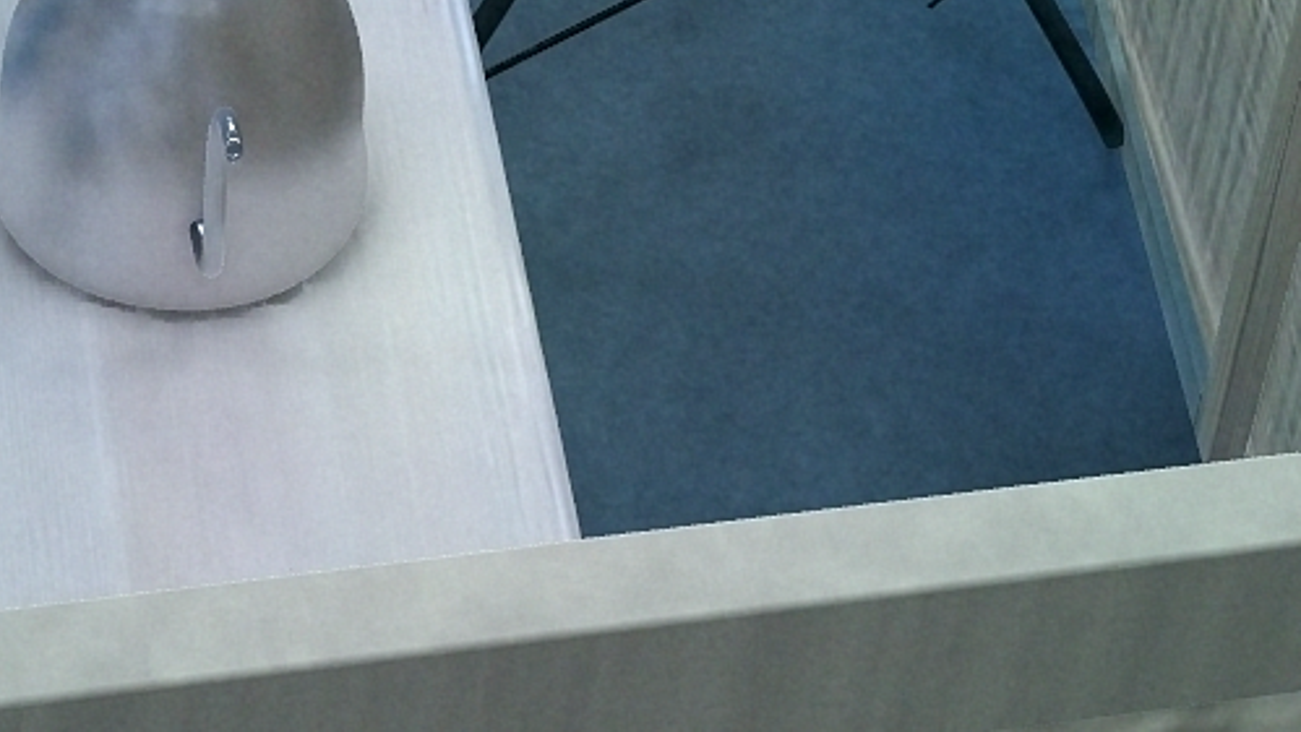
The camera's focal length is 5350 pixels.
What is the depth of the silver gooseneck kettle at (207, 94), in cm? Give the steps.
Physical size: about 14.4 cm
Endpoints: (0, 81), (364, 104)
Apparent size = sqrt((364 - 0)^2 + (104 - 81)^2) = 365 px
Distance = focal length * physical size / apparent size = 5350 * 14.4 / 365 = 211.1 cm
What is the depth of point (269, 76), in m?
2.07
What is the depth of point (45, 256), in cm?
213.2
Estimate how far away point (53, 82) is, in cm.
208.5
